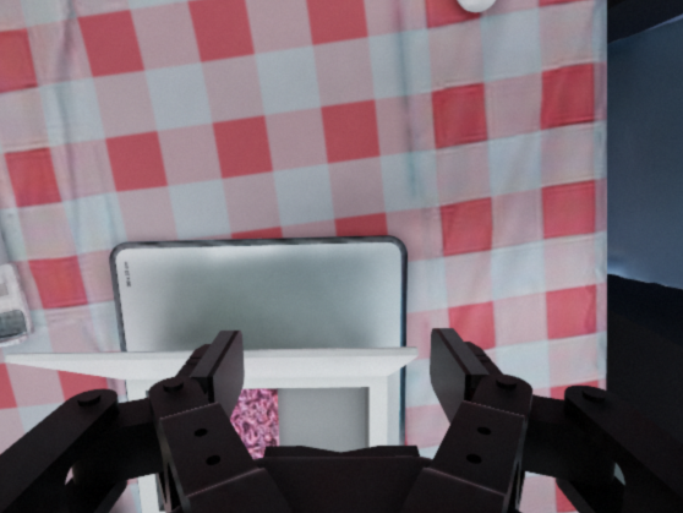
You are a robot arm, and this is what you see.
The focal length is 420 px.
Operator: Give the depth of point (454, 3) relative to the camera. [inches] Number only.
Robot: 11.6
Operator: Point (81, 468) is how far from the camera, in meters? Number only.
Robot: 0.097
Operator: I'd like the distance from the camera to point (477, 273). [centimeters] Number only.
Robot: 33.6
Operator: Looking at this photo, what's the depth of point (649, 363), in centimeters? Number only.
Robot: 50.5
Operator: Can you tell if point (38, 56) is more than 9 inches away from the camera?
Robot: yes
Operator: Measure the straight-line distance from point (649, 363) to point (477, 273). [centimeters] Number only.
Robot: 31.9
